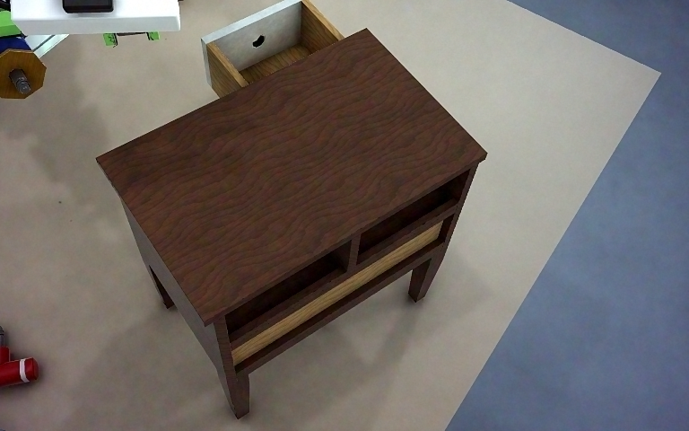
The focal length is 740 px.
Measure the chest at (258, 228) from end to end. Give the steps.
Real span ≈ 26.5 cm
Opposite edges: (158, 293), (445, 110)
Span in pixels = sqrt((445 - 158)^2 + (293 - 110)^2) = 340 px
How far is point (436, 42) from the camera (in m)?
0.905
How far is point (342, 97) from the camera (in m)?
0.544
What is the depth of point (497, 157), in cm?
81.9
